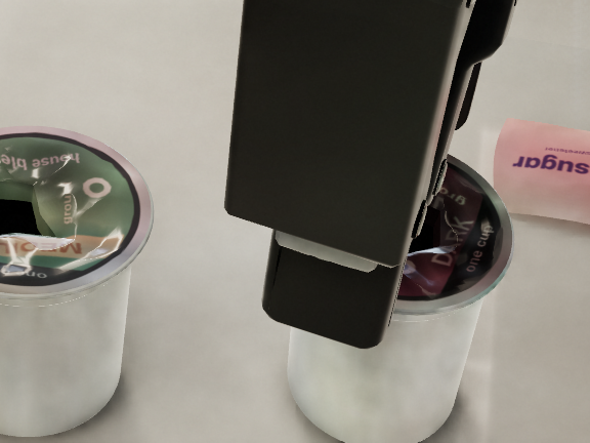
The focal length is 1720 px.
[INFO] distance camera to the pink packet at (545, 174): 40.8 cm
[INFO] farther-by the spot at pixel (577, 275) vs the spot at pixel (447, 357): 5.8 cm
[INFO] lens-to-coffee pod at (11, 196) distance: 33.1 cm
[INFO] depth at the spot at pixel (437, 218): 33.5 cm
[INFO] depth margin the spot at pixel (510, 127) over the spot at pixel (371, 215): 18.6 cm
